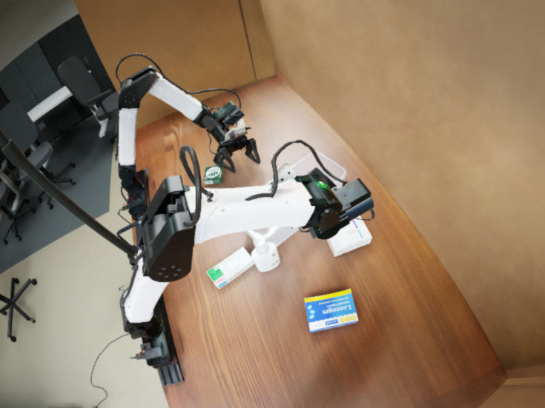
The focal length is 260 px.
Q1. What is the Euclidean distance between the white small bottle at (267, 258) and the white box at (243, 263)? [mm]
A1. 85

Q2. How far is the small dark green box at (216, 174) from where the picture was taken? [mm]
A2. 861

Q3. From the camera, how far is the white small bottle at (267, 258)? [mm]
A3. 606

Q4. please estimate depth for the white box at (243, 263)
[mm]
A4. 658

